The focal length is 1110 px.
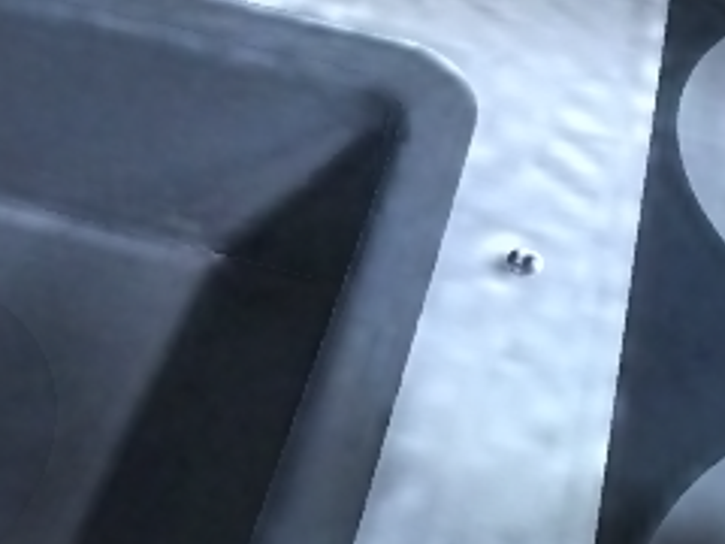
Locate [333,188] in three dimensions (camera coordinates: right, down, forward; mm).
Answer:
(-7, -21, 276)

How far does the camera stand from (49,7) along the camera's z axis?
0.848ft

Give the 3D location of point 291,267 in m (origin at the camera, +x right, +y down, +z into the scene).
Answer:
(-0.019, -0.001, 0.300)

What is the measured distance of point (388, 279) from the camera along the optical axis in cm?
21.2

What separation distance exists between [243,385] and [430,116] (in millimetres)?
87

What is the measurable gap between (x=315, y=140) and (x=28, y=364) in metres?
0.09

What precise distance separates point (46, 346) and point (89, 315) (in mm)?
13

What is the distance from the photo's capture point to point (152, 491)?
0.26 meters

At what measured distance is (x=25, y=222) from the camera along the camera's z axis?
309 mm

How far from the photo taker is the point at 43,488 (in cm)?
26.2

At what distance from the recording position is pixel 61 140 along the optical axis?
0.948 feet

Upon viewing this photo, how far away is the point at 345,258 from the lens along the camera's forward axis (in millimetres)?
291

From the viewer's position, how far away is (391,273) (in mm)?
213

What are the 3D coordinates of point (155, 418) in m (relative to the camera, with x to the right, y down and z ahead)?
(-0.050, 0.035, 0.274)

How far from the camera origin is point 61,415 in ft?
0.90

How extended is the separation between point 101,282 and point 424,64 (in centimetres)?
10.8
